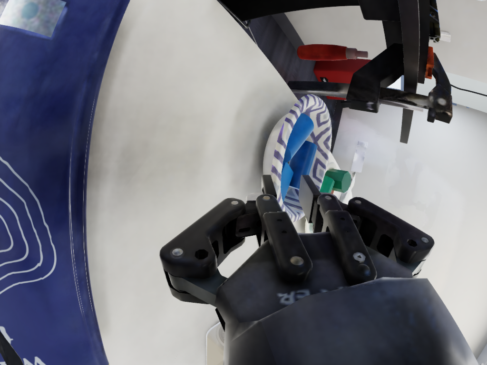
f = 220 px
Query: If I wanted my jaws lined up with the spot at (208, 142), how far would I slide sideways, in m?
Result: 0.060 m left.
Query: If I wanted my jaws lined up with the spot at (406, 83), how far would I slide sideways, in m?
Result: 0.144 m right.
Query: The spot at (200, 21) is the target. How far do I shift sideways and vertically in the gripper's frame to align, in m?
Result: 0.064 m left and 0.128 m up.
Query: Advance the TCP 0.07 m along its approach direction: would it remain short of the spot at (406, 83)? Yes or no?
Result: No.
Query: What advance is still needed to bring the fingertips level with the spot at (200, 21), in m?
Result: 0.013 m.
